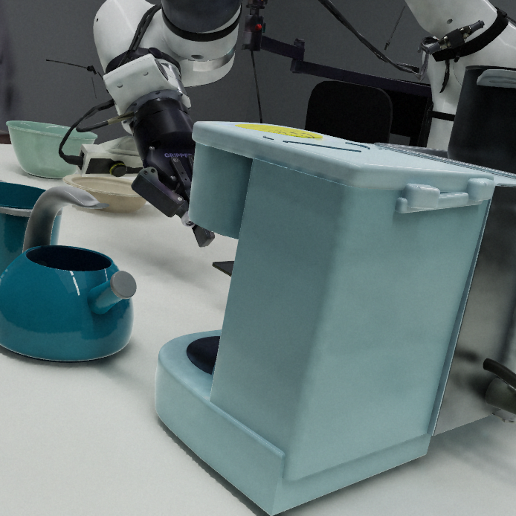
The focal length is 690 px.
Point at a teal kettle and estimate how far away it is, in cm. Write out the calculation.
Pixel: (56, 288)
Edges: (18, 256), (133, 313)
Span in the image = sqrt((133 - 18)^2 + (313 - 256)^2) = 128 px
Actual span ≈ 10.4 cm
Depth = focal length * actual span / span in the image = 690 * 10.4 / 128 = 56.1 cm
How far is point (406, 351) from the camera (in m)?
0.419
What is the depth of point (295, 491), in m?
0.393
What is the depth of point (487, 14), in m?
1.173
